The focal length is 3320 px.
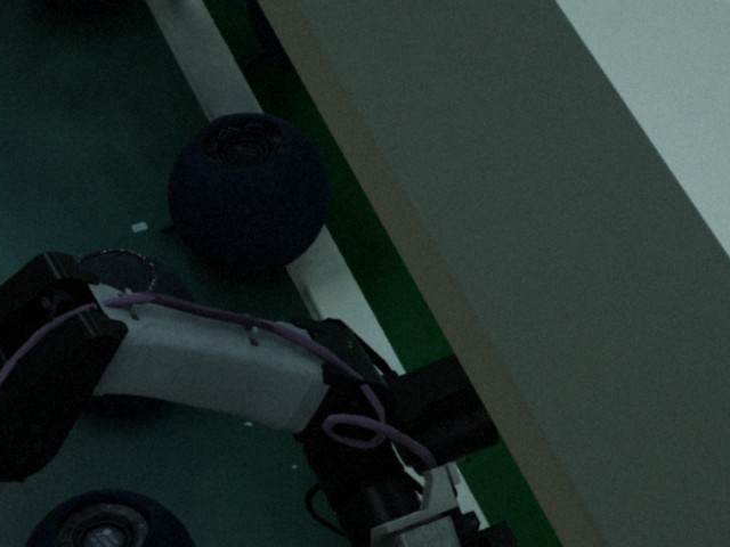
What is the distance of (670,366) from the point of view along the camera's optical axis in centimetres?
107.0

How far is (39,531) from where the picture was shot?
233.9cm

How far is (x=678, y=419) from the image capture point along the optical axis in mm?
1052

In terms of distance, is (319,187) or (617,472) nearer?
(617,472)

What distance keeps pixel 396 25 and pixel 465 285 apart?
146mm

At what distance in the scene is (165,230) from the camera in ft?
8.940

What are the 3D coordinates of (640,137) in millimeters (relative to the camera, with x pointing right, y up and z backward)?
(96, 48, -1159)

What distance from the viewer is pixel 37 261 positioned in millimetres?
2126

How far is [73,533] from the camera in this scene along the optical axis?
2340 millimetres

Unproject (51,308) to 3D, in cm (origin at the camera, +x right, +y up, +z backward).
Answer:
(-19.8, -2.2, -210.0)

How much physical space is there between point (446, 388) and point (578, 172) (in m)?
1.141

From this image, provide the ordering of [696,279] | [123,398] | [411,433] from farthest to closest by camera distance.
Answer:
[123,398] > [411,433] > [696,279]

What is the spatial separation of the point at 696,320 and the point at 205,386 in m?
1.099

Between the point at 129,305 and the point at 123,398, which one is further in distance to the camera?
the point at 123,398

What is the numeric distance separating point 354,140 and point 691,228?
13.9 cm

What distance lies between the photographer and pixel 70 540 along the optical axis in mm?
2332

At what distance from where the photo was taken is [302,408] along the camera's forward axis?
7.219ft

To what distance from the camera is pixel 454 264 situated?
111.3cm

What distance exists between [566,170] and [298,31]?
139 millimetres

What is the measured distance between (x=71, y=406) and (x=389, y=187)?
0.962 meters

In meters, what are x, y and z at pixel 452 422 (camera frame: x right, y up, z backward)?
(0.060, -0.103, -2.289)

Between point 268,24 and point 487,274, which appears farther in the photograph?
point 268,24

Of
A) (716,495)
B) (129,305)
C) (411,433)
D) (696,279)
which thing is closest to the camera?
(716,495)
